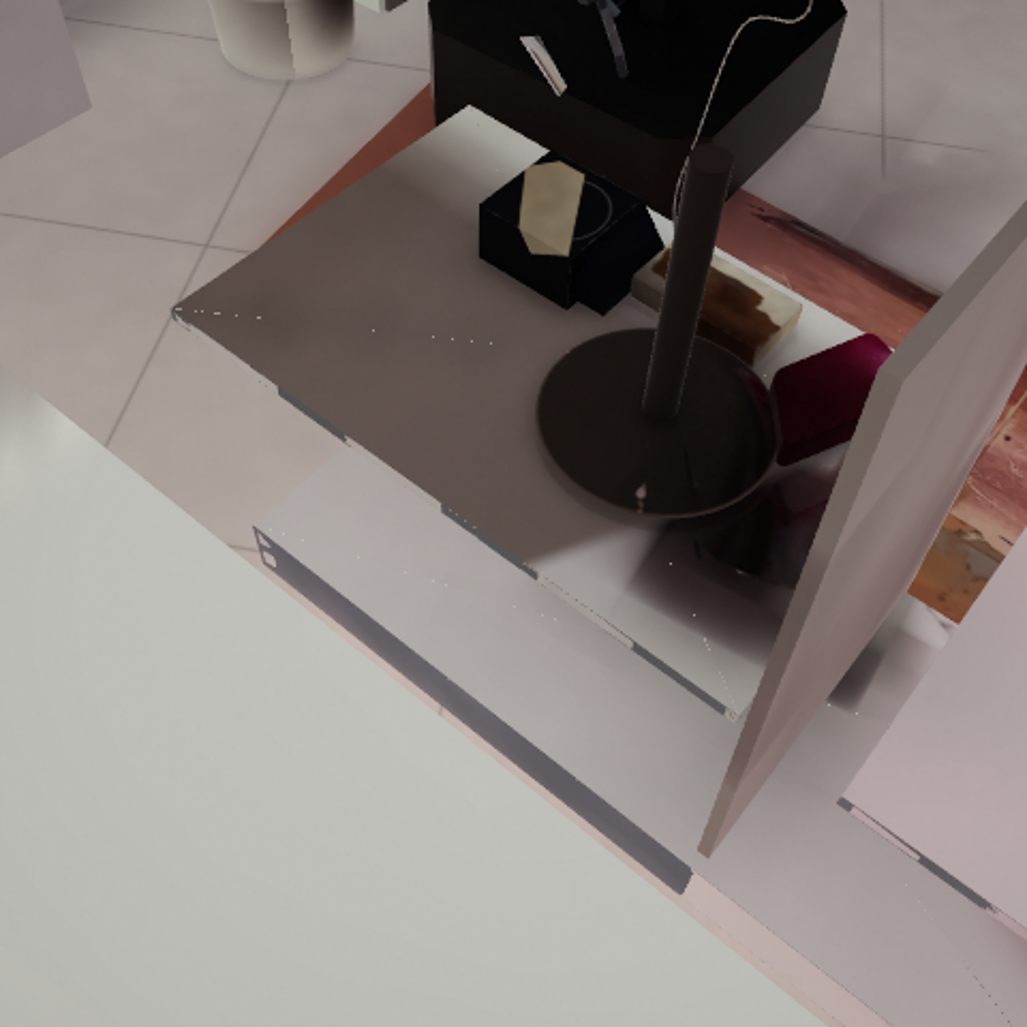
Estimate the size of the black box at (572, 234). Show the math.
Physical span ~ 17.5 cm
Opposite edges: (497, 190), (635, 272)
Span in the image = sqrt((635 - 497)**2 + (272 - 190)**2) = 161 px
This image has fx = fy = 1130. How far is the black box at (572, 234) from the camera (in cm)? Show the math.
Distance from the camera = focal length * physical span / span in the image = 1130 * 17.5 / 161 = 122.8 cm
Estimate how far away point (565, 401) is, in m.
1.143
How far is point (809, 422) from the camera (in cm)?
112.0
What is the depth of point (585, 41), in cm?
200.2
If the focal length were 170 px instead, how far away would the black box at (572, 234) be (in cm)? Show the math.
Distance from the camera = focal length * physical span / span in the image = 170 * 17.5 / 161 = 18.5 cm
